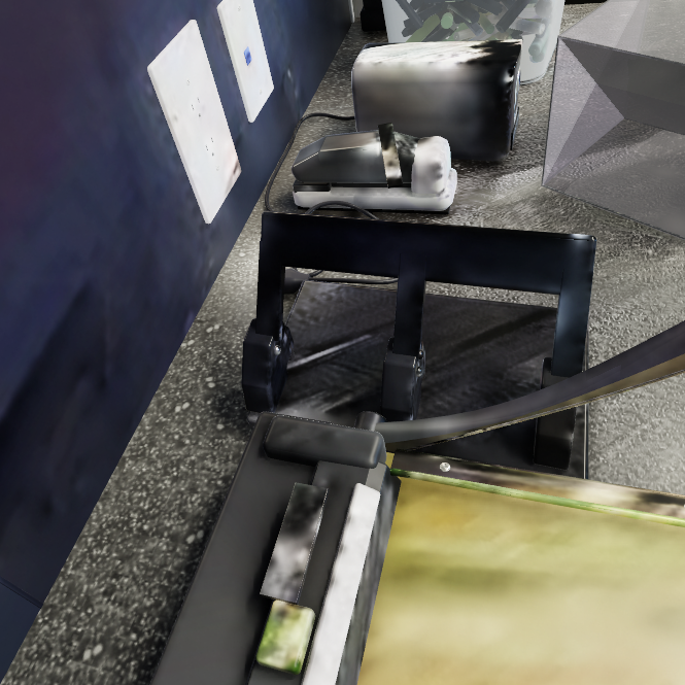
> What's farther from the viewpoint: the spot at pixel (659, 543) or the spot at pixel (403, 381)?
the spot at pixel (403, 381)
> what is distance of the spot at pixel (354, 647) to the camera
0.31 metres
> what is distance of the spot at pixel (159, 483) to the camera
0.46 metres
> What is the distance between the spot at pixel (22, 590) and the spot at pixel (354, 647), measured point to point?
0.23 metres
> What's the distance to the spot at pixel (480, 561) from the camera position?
0.34 metres
